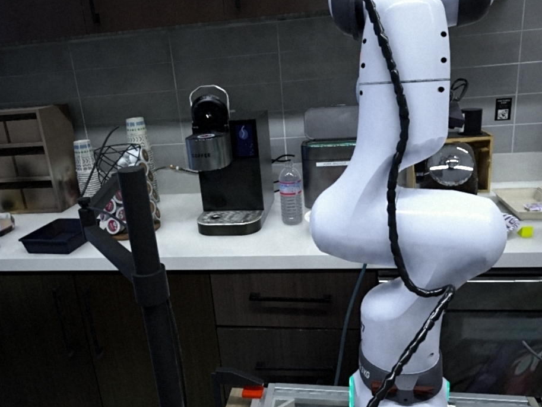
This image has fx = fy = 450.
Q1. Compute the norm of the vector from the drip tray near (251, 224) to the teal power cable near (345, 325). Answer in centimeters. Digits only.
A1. 39

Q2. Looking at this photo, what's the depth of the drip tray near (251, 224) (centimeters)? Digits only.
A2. 133

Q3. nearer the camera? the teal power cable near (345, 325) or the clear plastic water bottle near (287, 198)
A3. teal power cable

